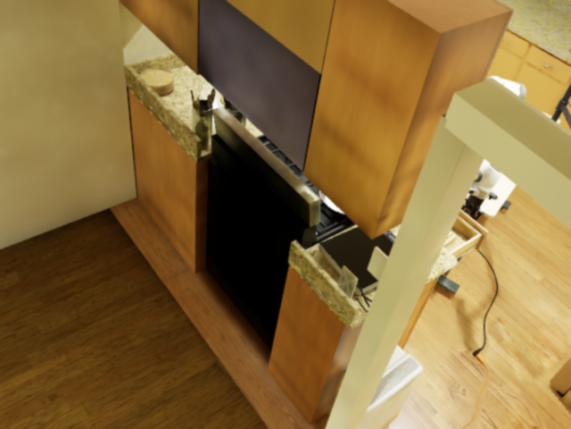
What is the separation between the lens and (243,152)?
8.697 feet

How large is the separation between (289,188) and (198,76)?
1323 millimetres

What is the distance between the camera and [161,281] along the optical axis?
347.1cm

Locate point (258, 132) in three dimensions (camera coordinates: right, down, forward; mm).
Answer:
(-146, -439, 3082)

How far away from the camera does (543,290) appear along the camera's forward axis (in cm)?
378.4

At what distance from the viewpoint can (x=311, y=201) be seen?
2336 millimetres

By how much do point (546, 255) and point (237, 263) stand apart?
2.281 meters

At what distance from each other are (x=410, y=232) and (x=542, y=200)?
1.482 feet

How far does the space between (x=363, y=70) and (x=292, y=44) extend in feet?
1.117

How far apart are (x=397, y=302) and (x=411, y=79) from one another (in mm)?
672

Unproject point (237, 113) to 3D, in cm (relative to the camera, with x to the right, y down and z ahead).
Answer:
(-24.2, -51.3, 290.3)

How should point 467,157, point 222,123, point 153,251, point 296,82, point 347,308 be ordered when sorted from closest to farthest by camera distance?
point 467,157 → point 296,82 → point 347,308 → point 222,123 → point 153,251

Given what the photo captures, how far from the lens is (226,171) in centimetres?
282.6

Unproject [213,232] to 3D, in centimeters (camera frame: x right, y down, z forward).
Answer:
(-40.4, 10.3, 322.3)

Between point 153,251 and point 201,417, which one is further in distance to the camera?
point 153,251

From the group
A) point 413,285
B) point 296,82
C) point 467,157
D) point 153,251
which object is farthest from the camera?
point 153,251

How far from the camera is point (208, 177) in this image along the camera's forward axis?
9.857 feet

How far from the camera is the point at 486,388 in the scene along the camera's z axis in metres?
3.225

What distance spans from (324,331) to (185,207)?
1208 mm

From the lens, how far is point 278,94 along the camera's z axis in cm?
208.8

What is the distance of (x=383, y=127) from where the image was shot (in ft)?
5.603

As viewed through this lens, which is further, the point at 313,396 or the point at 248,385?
the point at 248,385

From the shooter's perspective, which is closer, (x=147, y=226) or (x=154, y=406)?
(x=154, y=406)
